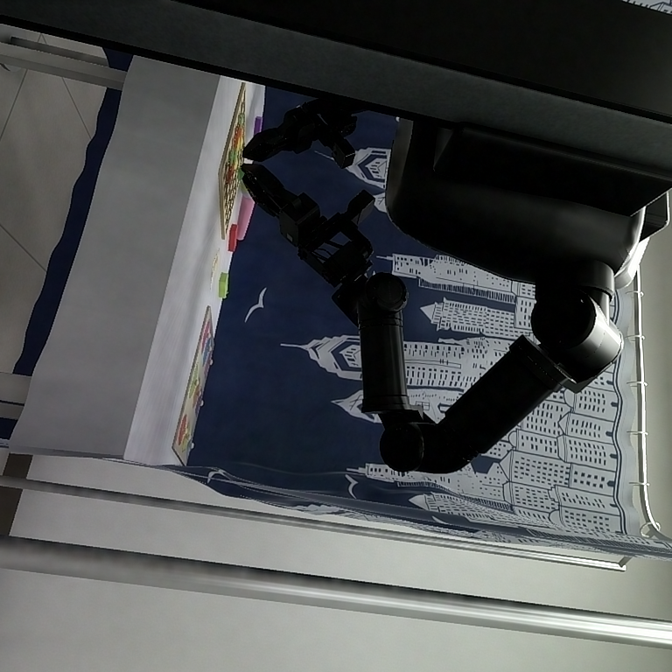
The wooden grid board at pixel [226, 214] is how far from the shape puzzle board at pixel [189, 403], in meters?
0.38
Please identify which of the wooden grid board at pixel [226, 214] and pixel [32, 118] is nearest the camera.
wooden grid board at pixel [226, 214]
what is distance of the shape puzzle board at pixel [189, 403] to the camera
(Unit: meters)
0.98
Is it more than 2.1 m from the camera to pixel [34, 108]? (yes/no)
no
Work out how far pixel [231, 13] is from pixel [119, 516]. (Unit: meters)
1.87
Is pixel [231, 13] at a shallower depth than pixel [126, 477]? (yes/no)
yes
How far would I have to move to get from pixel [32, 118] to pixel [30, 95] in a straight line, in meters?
0.07
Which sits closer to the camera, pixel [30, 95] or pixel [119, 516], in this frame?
pixel [30, 95]
